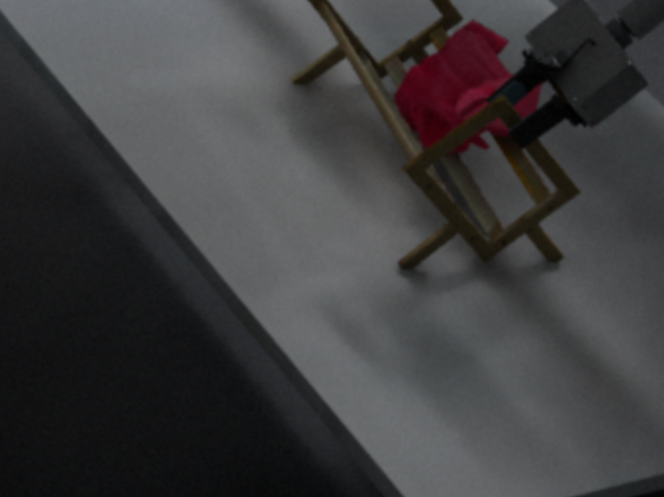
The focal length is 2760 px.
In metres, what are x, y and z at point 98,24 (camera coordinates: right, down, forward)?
(-0.300, -0.289, 3.551)

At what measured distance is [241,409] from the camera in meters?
4.176

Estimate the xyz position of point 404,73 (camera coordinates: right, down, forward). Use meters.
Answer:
(0.093, -0.225, 3.532)

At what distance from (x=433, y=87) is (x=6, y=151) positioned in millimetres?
1349

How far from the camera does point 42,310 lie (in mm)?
4269

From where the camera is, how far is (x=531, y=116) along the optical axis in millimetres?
3141

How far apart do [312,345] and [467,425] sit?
7.84 inches

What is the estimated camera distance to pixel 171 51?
3.535 meters

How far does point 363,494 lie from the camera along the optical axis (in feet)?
13.378

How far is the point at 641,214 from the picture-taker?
3.466 m

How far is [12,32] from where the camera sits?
3505mm

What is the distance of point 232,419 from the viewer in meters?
4.152

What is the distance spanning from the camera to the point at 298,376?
120.06 inches

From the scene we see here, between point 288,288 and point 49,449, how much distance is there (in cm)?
94.2

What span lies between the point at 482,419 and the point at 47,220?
1568mm

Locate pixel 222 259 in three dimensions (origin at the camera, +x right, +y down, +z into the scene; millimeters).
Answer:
(-126, 12, 3186)

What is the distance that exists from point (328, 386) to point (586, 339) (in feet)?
1.163
